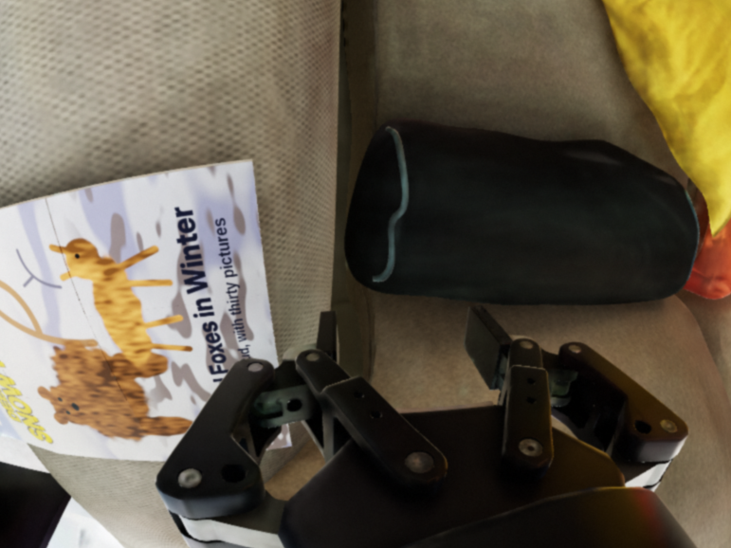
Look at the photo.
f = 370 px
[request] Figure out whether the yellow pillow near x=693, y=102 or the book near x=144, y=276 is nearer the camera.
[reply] book
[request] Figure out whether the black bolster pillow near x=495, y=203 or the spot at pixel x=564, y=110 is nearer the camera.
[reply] black bolster pillow near x=495, y=203
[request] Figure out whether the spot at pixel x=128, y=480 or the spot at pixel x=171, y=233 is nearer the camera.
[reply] spot at pixel x=171, y=233
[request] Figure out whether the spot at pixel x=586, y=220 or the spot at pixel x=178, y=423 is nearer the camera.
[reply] spot at pixel x=178, y=423
